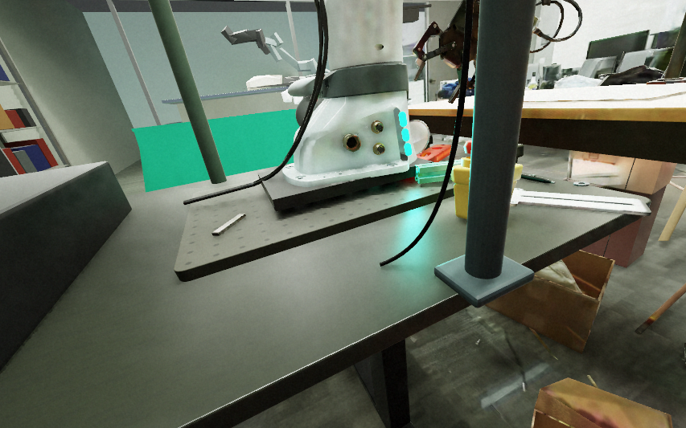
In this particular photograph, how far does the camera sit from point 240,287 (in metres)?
0.257

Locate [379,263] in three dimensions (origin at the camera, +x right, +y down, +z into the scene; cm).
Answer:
(3.6, 4.8, 25.8)

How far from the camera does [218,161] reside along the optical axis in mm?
627

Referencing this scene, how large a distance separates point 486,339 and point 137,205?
1.160 meters

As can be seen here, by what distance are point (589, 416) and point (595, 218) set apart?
605mm

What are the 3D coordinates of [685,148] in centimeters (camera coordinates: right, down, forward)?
(50.6, -9.7, 36.8)

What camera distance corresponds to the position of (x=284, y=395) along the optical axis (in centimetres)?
16.8

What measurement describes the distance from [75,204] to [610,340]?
149.0 cm

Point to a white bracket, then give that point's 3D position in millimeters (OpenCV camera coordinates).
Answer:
(518, 193), at (234, -26, 349)

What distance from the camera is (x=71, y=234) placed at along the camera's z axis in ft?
1.106

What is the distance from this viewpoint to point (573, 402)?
577 millimetres

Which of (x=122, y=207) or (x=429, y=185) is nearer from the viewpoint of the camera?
(x=429, y=185)

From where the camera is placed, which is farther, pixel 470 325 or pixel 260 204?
pixel 470 325

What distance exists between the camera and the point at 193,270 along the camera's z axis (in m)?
0.280

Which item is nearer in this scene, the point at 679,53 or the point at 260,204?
the point at 260,204

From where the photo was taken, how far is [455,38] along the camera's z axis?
1.778ft

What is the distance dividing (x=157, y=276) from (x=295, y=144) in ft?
0.736

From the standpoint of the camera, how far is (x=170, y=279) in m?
0.291
